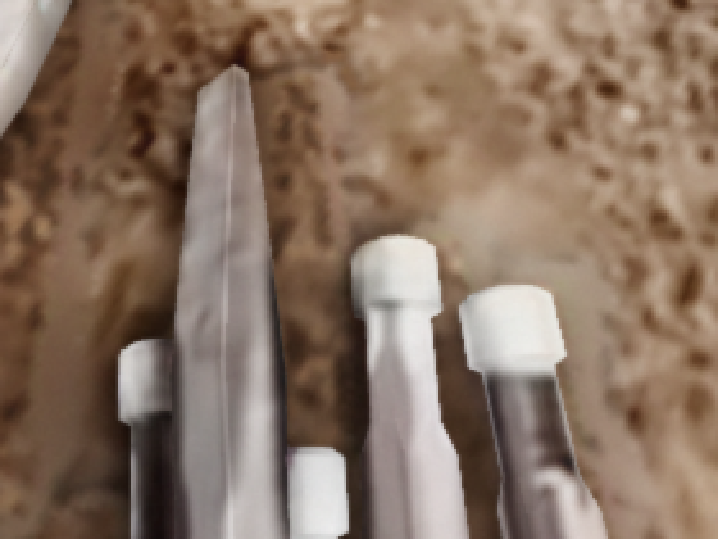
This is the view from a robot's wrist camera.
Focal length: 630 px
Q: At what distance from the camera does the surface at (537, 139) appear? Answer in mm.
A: 187 millimeters.
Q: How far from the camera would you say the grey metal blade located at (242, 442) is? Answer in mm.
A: 119 millimeters.
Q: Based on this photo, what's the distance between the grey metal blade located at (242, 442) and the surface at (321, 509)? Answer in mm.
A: 21 millimeters.
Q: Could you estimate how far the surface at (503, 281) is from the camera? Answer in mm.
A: 171 millimeters.
